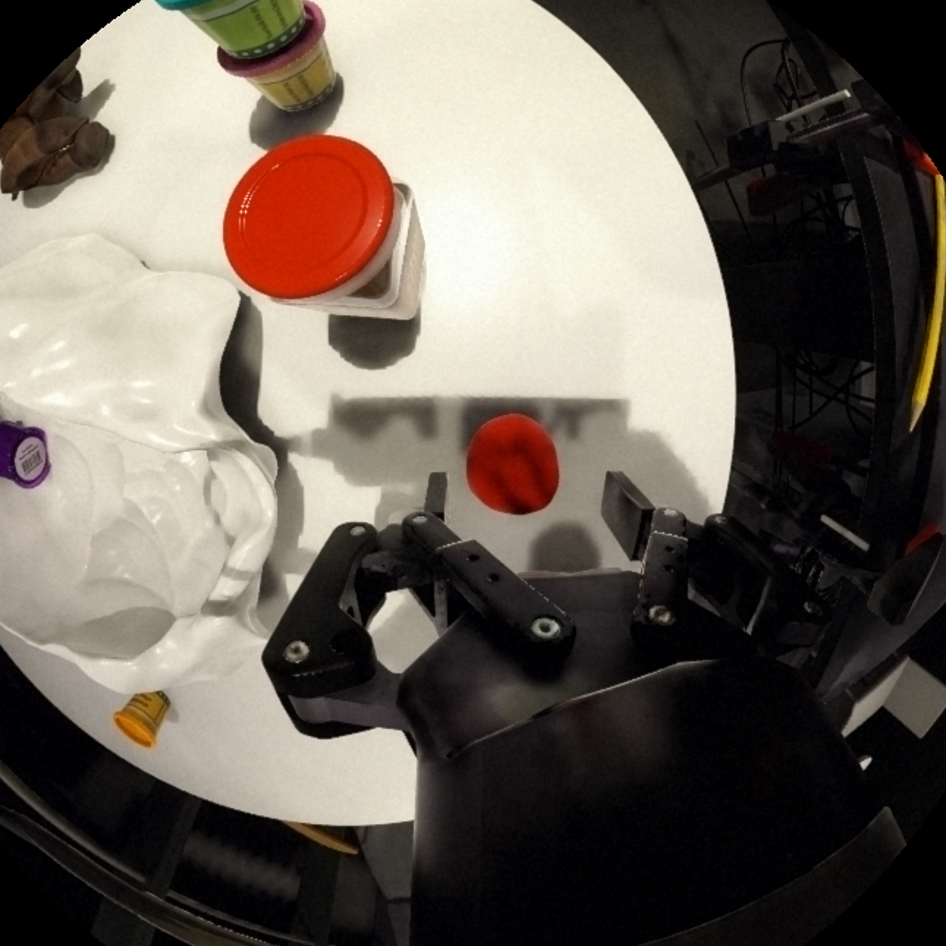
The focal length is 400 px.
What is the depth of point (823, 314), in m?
0.196
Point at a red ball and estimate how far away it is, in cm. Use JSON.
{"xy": [505, 461], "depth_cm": 16.2}
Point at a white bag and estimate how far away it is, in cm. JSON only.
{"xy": [103, 566], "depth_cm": 21.6}
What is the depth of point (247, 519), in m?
0.177
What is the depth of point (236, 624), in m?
0.162
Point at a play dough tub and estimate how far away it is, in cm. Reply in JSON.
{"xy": [138, 707], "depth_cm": 25.2}
